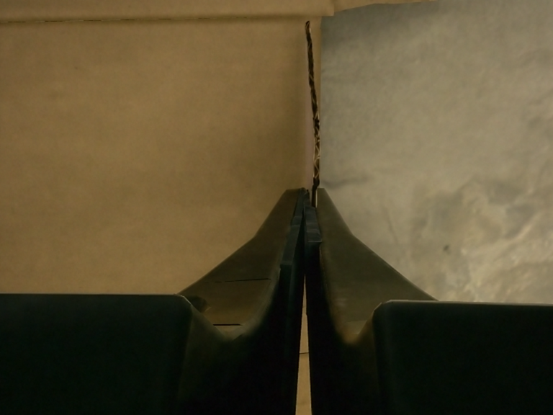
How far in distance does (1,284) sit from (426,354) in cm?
17.6

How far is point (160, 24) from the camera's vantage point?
15.7 cm

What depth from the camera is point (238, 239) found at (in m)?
0.181

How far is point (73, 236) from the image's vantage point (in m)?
0.177

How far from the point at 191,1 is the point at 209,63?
1.7 centimetres

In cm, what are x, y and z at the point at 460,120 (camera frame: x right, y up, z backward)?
(6.8, 3.2, -21.5)

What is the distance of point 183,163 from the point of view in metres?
0.171

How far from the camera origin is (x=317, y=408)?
0.371ft

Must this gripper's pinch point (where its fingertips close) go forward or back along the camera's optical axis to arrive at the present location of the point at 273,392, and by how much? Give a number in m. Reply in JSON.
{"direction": "back", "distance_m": 0.058}

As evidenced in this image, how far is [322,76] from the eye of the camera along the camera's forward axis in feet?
0.671

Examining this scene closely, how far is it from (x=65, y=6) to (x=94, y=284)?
0.083 metres

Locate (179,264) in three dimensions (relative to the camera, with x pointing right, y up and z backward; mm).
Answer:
(-30, -18, -183)

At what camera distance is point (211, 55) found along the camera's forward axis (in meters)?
0.160

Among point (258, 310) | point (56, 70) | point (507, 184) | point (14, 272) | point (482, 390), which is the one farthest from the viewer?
point (507, 184)

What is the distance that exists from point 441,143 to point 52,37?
0.138m

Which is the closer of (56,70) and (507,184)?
(56,70)

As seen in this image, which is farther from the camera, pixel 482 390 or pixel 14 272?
pixel 14 272

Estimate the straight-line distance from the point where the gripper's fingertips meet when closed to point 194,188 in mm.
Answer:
44

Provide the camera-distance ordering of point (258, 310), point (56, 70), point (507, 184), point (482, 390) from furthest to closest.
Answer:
point (507, 184) → point (56, 70) → point (258, 310) → point (482, 390)

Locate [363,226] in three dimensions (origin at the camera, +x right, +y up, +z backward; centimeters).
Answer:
(3.4, -0.7, -22.4)

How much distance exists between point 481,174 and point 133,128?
13.2cm

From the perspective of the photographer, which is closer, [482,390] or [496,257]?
[482,390]

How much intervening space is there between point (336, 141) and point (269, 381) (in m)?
0.138

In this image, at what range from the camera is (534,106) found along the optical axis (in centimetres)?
21.6

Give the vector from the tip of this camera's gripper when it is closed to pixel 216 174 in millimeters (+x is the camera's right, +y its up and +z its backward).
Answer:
(-24, 3, -31)

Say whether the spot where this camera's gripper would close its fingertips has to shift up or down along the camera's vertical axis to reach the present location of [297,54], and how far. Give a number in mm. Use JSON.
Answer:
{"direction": "up", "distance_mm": 36}

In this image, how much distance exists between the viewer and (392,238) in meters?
0.227
